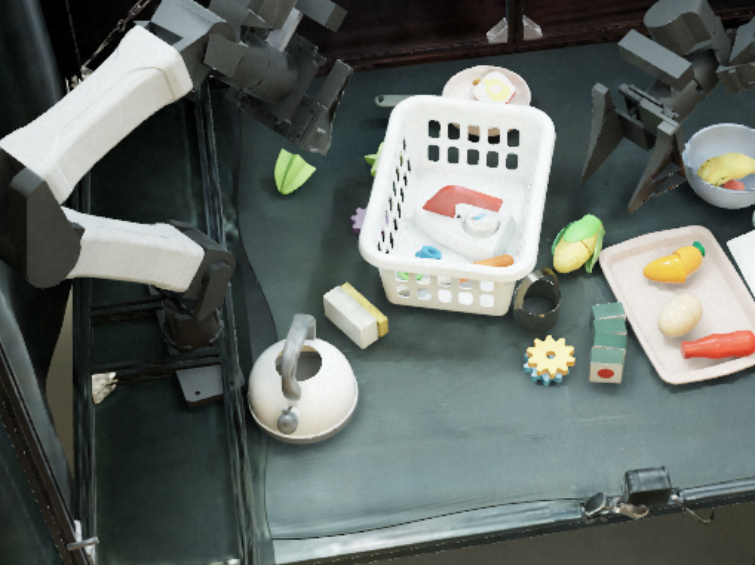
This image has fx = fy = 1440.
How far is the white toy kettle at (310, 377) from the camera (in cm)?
158.1
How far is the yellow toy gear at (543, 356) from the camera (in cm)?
165.1
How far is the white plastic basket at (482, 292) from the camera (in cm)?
167.4
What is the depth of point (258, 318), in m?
1.706
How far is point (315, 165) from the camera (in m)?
1.858
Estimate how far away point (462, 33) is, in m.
1.982
